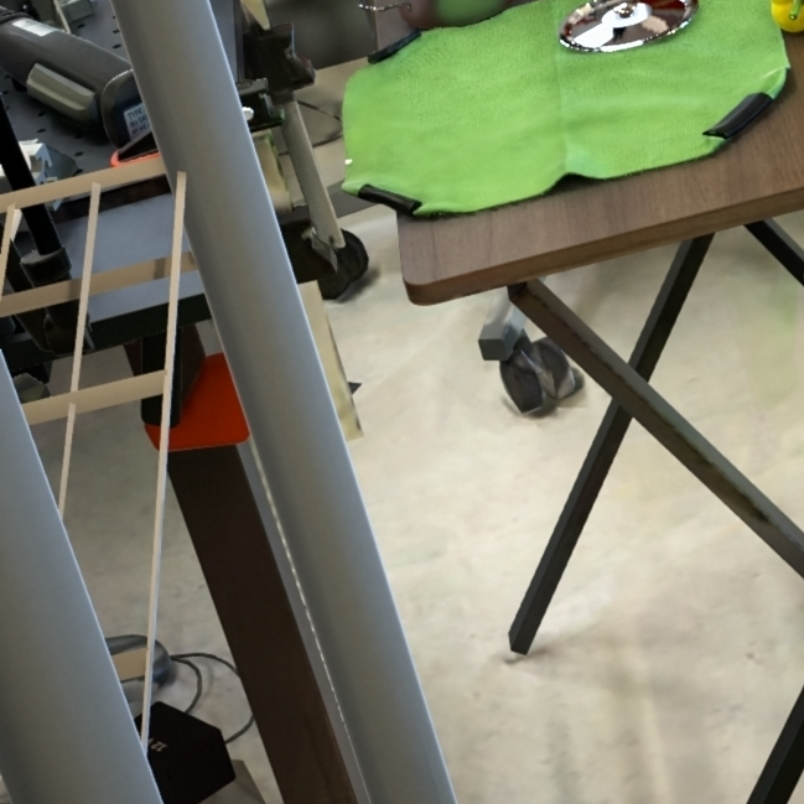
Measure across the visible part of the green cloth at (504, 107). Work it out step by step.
True size ≈ 29.7 cm
Opposite edges: (344, 149), (781, 35)
Size in the image = √((781 - 344)² + (149 - 35)²) = 452 px
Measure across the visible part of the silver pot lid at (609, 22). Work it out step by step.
True size ≈ 9.8 cm
Opposite edges: (557, 35), (698, 0)
Size in the image = √((698 - 557)² + (35 - 0)²) = 145 px
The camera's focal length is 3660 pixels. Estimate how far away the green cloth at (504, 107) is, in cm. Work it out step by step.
Depth = focal length × true size / size in the image = 3660 × 29.7 / 452 = 240.5 cm
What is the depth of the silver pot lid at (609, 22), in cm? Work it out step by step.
Depth = focal length × true size / size in the image = 3660 × 9.8 / 145 = 247.4 cm
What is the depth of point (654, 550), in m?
3.202
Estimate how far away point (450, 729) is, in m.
3.039
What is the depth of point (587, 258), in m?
2.223
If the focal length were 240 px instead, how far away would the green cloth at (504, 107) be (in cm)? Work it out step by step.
Depth = focal length × true size / size in the image = 240 × 29.7 / 452 = 15.8 cm
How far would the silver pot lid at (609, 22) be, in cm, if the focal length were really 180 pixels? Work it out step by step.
Depth = focal length × true size / size in the image = 180 × 9.8 / 145 = 12.2 cm
